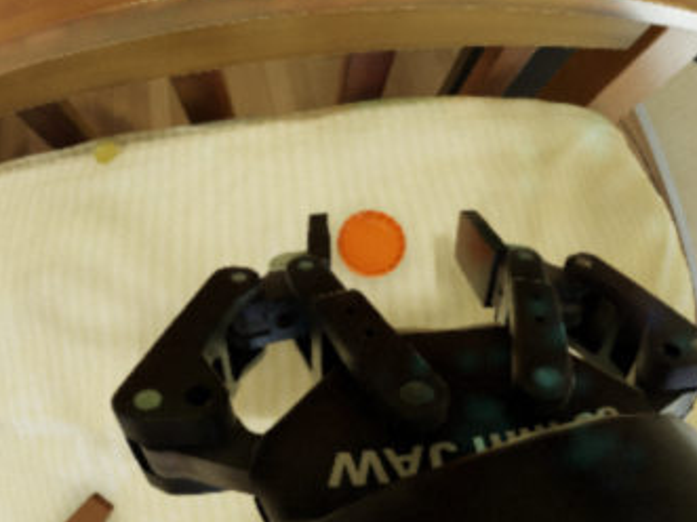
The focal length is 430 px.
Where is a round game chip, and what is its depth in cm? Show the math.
Position in the image: (373, 253)
Endpoints: (336, 244), (406, 244)
Apparent size = 406 − 336 = 70 px
Physical size ≈ 3.2 cm
Distance from the camera = focal length × physical size / apparent size = 430 × 3.2 / 70 = 19.7 cm
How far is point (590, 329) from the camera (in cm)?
11.3
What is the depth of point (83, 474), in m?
0.176
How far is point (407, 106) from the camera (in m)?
0.236
